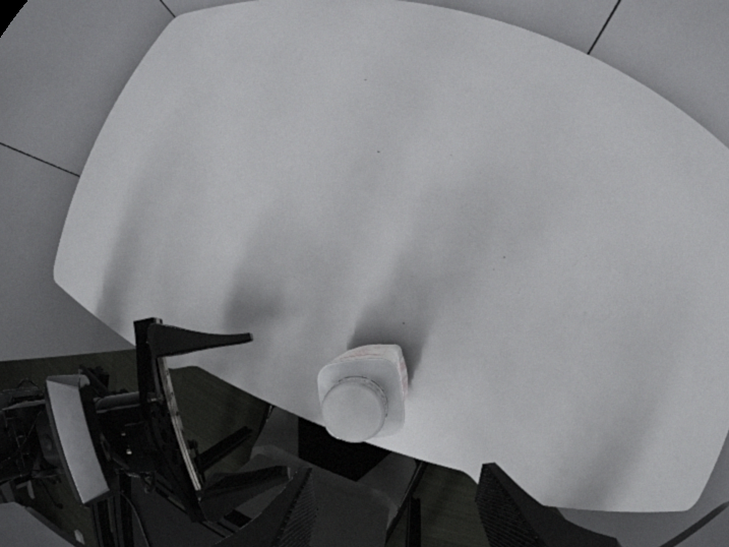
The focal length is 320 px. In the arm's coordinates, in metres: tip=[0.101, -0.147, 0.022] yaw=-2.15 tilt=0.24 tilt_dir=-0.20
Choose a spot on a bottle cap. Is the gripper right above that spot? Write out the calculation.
Bottle cap: pixel (344, 405)
Where the gripper would land: (404, 418)
Offset right in the image: about -0.035 m
Offset up in the image: about 0.018 m
Image right, in the arm's axes = (cos(yaw), sin(yaw)) = (cos(-2.15), sin(-2.15)) = (-0.547, -0.837)
Image up, in the arm's axes = (-sin(yaw), cos(yaw)) = (0.837, -0.547)
Move = offset right * image right + offset up * image up = -0.035 * (-0.547, -0.837) + 0.018 * (0.837, -0.547) = (0.034, 0.019) m
New position = tip + move = (0.101, -0.147) + (0.034, 0.019) = (0.135, -0.128) m
Length of the move = sqrt(0.034^2 + 0.019^2) = 0.039 m
Lined up (within 0.02 m)? 0.039 >= 0.02, so no
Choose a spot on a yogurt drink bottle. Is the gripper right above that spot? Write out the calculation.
Yogurt drink bottle: pixel (373, 369)
Where the gripper would land: (404, 418)
Offset right in the image: about -0.020 m
Offset up in the image: about 0.036 m
Image right, in the arm's axes = (cos(yaw), sin(yaw)) = (cos(-2.15), sin(-2.15)) = (-0.547, -0.837)
Image up, in the arm's axes = (-sin(yaw), cos(yaw)) = (0.837, -0.547)
Move = offset right * image right + offset up * image up = -0.020 * (-0.547, -0.837) + 0.036 * (0.837, -0.547) = (0.041, -0.003) m
New position = tip + move = (0.101, -0.147) + (0.041, -0.003) = (0.142, -0.150) m
Length of the move = sqrt(0.041^2 + (-0.003)^2) = 0.041 m
Lined up (within 0.02 m)? 0.041 >= 0.02, so no
